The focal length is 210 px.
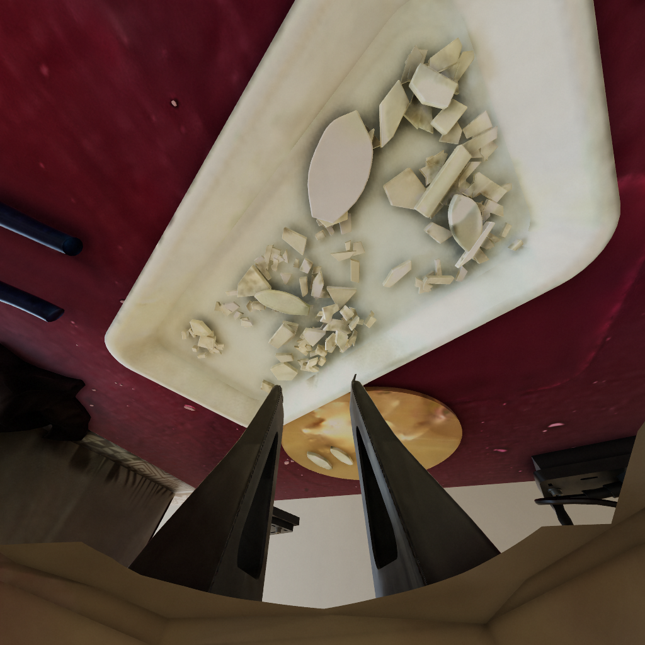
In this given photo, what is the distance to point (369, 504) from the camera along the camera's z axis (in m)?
0.08

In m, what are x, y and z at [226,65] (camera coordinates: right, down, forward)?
(-0.039, -0.104, 0.084)

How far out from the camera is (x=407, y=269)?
120mm

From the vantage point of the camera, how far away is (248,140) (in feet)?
0.26

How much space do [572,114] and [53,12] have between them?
0.639 feet

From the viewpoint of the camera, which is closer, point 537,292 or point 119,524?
point 537,292

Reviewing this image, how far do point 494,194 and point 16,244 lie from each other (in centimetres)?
27.7

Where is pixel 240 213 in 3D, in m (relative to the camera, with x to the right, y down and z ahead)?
(-0.043, -0.057, 0.108)

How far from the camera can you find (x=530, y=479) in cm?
29.0

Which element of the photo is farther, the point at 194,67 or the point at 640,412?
the point at 640,412

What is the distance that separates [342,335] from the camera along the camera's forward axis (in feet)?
0.46

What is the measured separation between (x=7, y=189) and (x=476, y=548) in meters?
0.24

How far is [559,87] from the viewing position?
0.07 m

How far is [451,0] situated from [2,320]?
1.092 ft

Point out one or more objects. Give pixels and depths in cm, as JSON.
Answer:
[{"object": "blue handled pliers", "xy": [59, 239], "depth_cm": 11.3}, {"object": "black cloth", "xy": [48, 402], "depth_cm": 20.8}]

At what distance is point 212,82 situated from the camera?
8.7cm

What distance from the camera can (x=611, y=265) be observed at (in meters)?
0.12

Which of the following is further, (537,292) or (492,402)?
(492,402)
